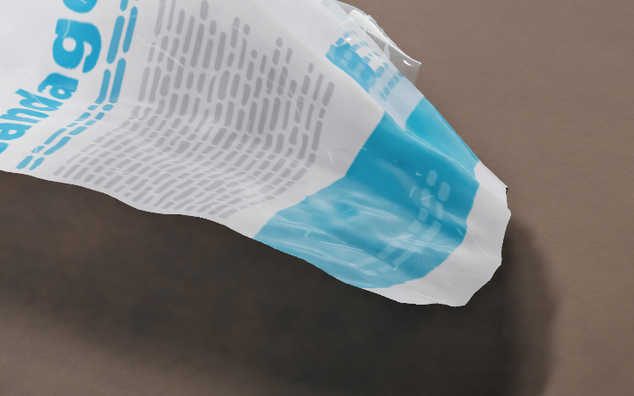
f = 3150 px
- Give the depth of point (487, 6) relative to the camera. Give it in centimetres.
- 60.5cm
- Give the depth of point (542, 212) relative to the camera. Give it in centimetres.
- 55.5cm
- Give the depth of point (421, 141) relative to the camera. Give it in centimetres.
- 52.7cm
- Give the depth of point (264, 223) relative to the camera. Give it in centimetres.
- 48.1cm
